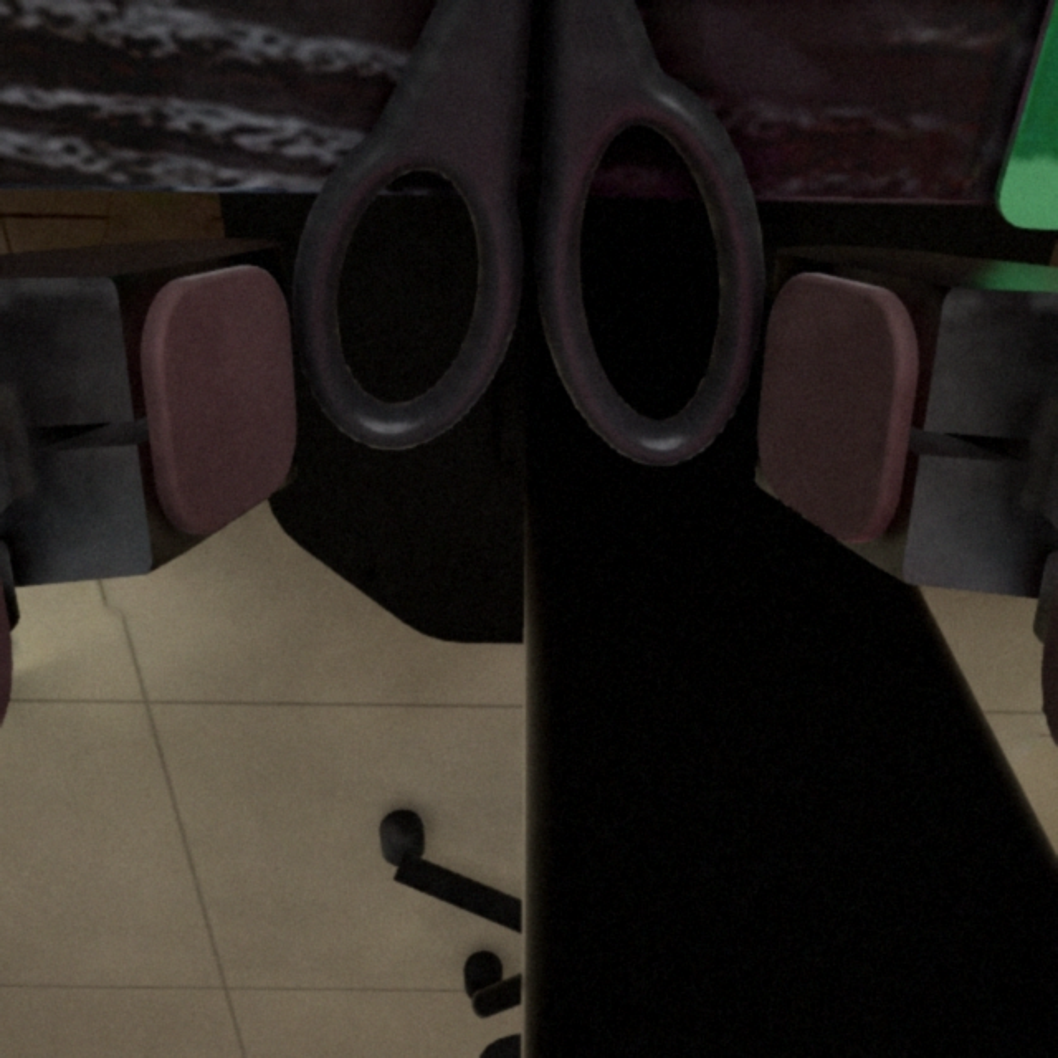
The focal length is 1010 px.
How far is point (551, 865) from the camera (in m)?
0.26
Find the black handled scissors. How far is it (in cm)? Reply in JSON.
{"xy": [475, 103], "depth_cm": 11.9}
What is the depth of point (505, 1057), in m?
0.90
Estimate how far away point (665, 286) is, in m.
0.58
